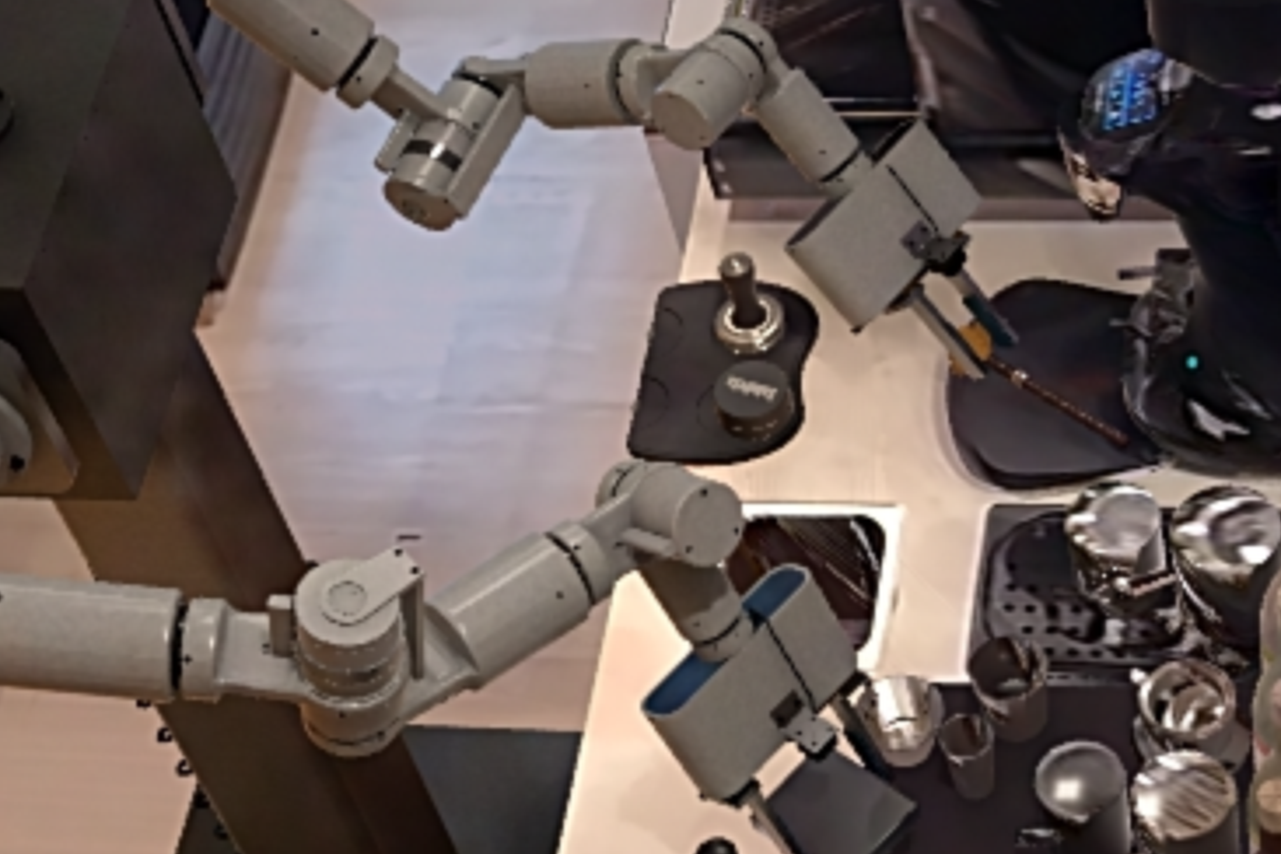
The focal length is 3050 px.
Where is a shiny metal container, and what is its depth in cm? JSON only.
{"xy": [1219, 540], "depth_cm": 235.6}
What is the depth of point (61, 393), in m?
2.122
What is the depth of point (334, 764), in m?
2.676
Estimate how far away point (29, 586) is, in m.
1.932
